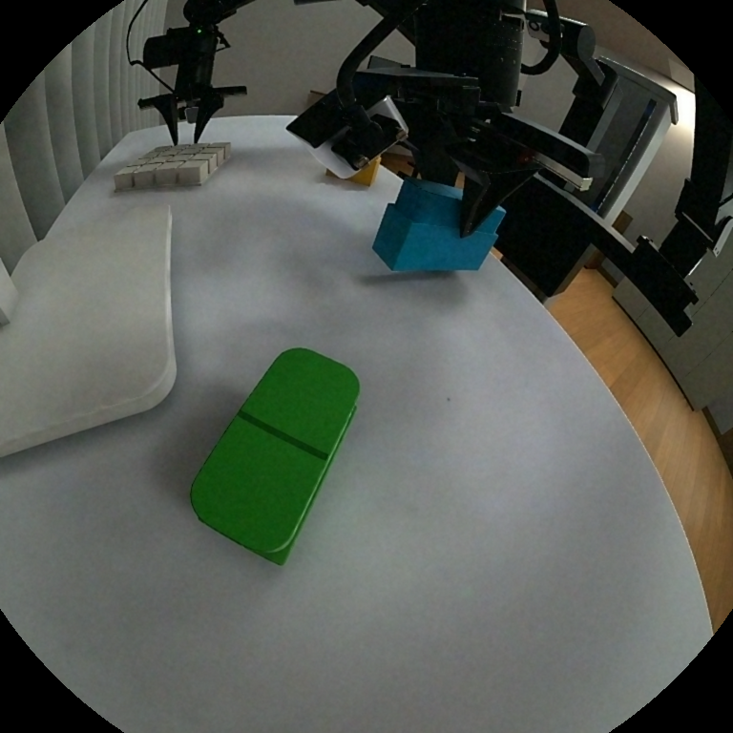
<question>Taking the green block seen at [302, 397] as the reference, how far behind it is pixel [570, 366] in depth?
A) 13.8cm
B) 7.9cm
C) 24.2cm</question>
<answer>A</answer>
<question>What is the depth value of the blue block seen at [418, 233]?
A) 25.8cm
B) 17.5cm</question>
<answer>B</answer>
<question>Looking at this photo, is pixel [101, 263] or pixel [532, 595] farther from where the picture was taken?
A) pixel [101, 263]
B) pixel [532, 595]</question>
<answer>A</answer>
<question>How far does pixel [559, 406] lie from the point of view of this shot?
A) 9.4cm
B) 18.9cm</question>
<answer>B</answer>
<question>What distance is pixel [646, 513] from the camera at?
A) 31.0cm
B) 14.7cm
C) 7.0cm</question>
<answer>B</answer>
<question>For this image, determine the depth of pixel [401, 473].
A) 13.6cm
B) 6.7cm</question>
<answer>A</answer>
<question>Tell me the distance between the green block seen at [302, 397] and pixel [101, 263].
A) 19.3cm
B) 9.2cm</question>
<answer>A</answer>
